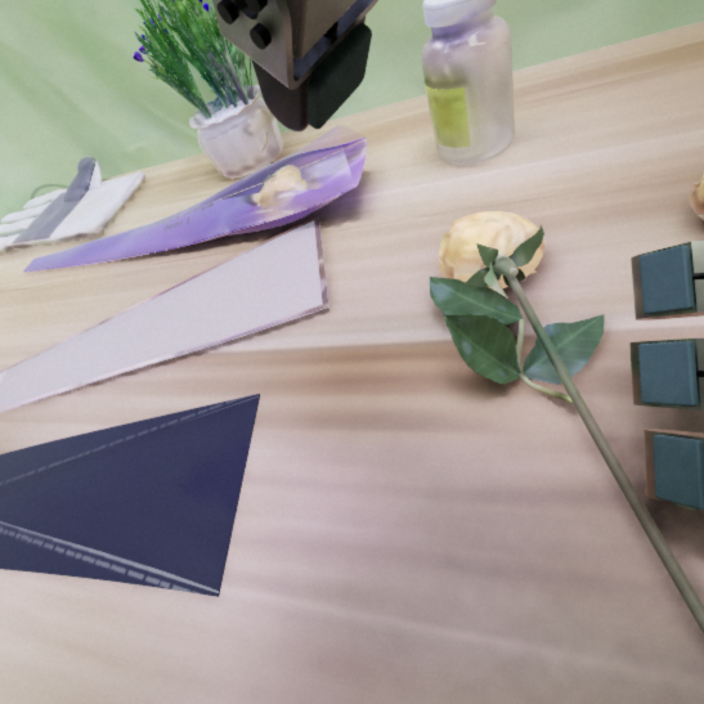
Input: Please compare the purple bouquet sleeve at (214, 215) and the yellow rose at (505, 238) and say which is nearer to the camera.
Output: yellow rose
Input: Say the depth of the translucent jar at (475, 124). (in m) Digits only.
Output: 0.323
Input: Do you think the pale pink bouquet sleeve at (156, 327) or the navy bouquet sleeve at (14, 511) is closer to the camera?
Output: navy bouquet sleeve
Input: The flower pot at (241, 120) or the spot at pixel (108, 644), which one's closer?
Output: spot at pixel (108, 644)
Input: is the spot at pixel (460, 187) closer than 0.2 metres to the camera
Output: no
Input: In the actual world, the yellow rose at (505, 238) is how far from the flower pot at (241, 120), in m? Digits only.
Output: 0.338
